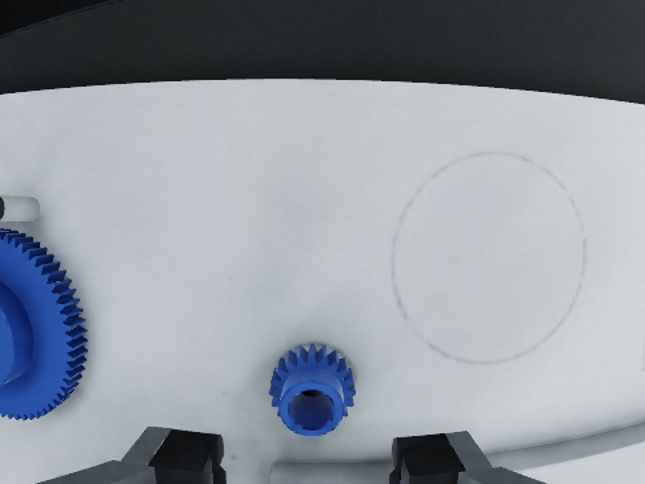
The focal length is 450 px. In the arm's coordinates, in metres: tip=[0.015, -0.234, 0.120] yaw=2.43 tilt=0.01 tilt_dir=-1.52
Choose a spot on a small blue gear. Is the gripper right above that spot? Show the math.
Small blue gear: at (309, 371)
Spot straight below the gripper: (311, 390)
Offset right in the picture ≈ -0.001 m
Offset up in the picture ≈ 0.011 m
Picture right, in the arm's axes = (cos(yaw), sin(yaw)) = (cos(2.43), sin(2.43)) = (-0.757, 0.653)
Picture up, in the arm's axes = (-sin(yaw), cos(yaw)) = (-0.653, -0.757)
Move = offset right * picture right + offset up * picture up = -0.001 * (-0.757, 0.653) + 0.011 * (-0.653, -0.757) = (-0.006, -0.009) m
New position = tip + move = (0.015, -0.234) + (-0.006, -0.009) = (0.009, -0.243) m
Length of the move = sqrt((-0.006)^2 + (-0.009)^2) = 0.011 m
Lined up (within 0.02 m)? 0.011 < 0.02, so yes
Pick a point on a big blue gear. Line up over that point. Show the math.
Big blue gear: at (1, 303)
Spot straight below the gripper: (311, 390)
Offset right in the picture ≈ -0.088 m
Offset up in the picture ≈ 0.023 m
Picture right, in the arm's axes = (cos(yaw), sin(yaw)) = (cos(2.43), sin(2.43)) = (-0.757, 0.653)
Picture up, in the arm's axes = (-sin(yaw), cos(yaw)) = (-0.653, -0.757)
Move = offset right * picture right + offset up * picture up = -0.088 * (-0.757, 0.653) + 0.023 * (-0.653, -0.757) = (0.052, -0.075) m
New position = tip + move = (0.015, -0.234) + (0.052, -0.075) = (0.067, -0.309) m
Length of the move = sqrt(0.052^2 + (-0.075)^2) = 0.091 m
Already lined up (within 0.02 m)? 0.091 >= 0.02, so no
